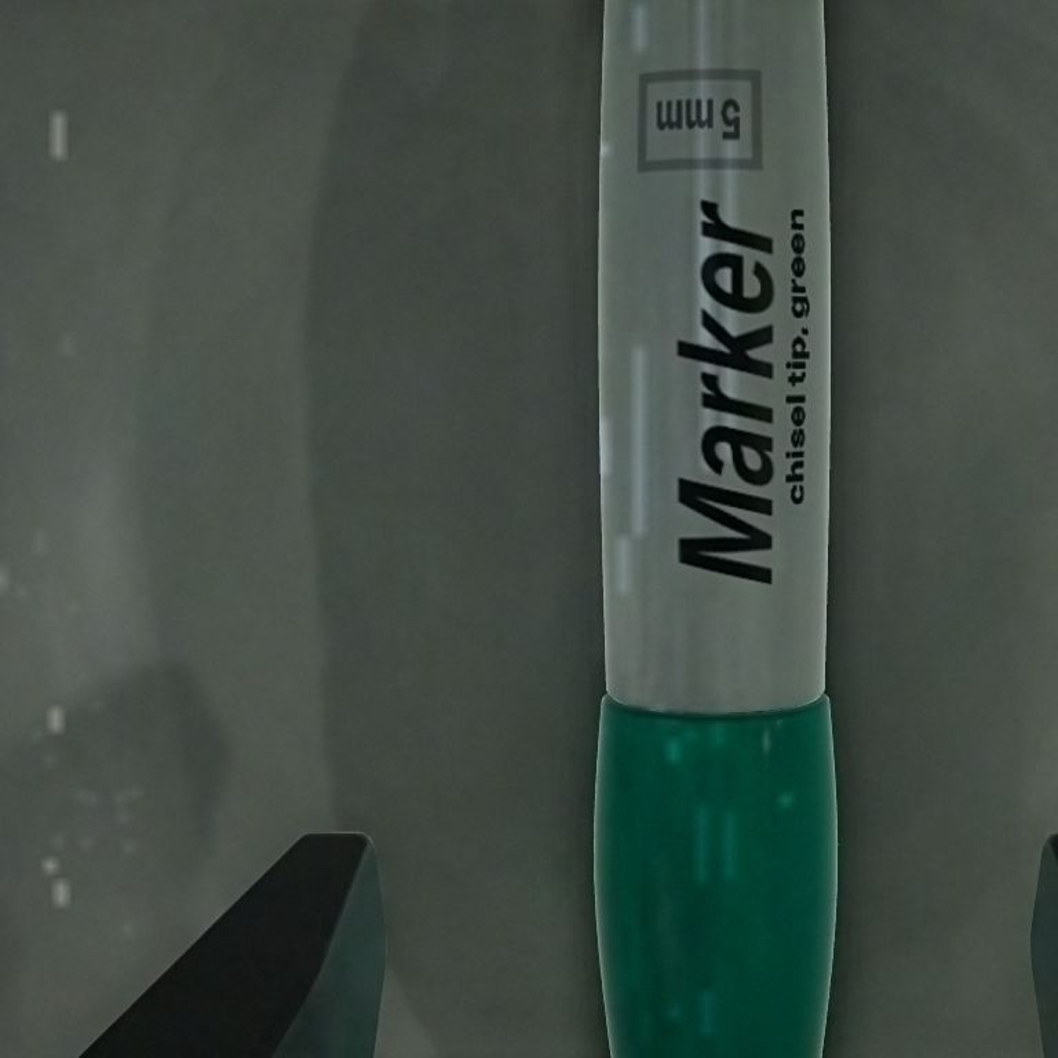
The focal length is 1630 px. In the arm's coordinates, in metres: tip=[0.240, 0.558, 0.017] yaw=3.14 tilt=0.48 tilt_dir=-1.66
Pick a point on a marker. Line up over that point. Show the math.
Marker: pixel (686, 430)
Spot straight below the gripper: (688, 775)
Gap right in the image ≈ 0.000 m
Gap up in the image ≈ 0.029 m
Image right, in the arm's axes = (cos(yaw), sin(yaw)) = (cos(3.14), sin(3.14)) = (-1.000, 0.002)
Image up, in the arm's axes = (-sin(yaw), cos(yaw)) = (-0.002, -1.000)
Move = gap right · image right + gap up · image up = 0.000 · (-1.000, 0.002) + 0.029 · (-0.002, -1.000) = (0.000, -0.029) m
New position = tip + move = (0.240, 0.558) + (0.000, -0.029) = (0.240, 0.529) m
Length of the move = √(0.000² + (-0.029)²) = 0.029 m
Lined up before moving (within 0.02 m)? 0.029 ≥ 0.02, so no
